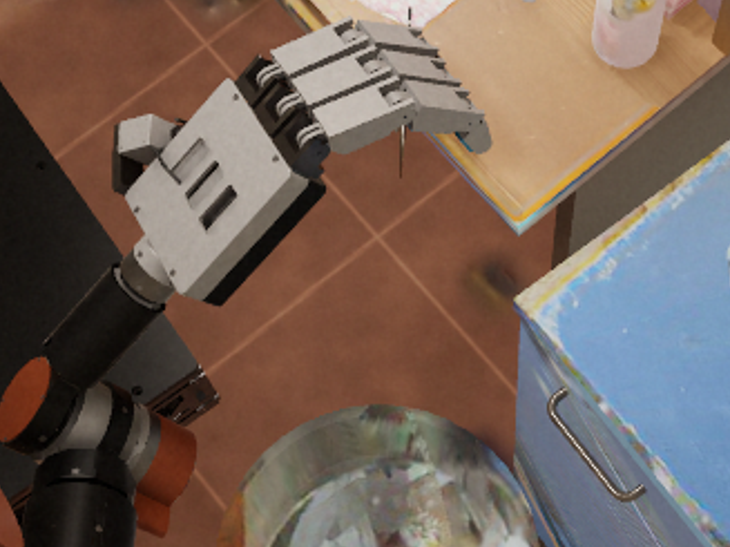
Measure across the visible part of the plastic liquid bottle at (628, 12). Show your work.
Real span ≈ 4.6 cm
Opposite edges: (596, 9), (662, 17)
Span in the image = √((662 - 596)² + (17 - 9)²) = 66 px
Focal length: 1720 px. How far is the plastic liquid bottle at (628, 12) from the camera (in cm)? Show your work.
Depth = focal length · real span / span in the image = 1720 · 4.6 / 66 = 119.9 cm
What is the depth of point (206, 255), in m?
1.106
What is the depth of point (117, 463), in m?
1.174
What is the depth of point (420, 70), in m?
1.142
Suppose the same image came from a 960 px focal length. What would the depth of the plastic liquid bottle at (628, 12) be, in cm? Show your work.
Depth = focal length · real span / span in the image = 960 · 4.6 / 66 = 66.9 cm
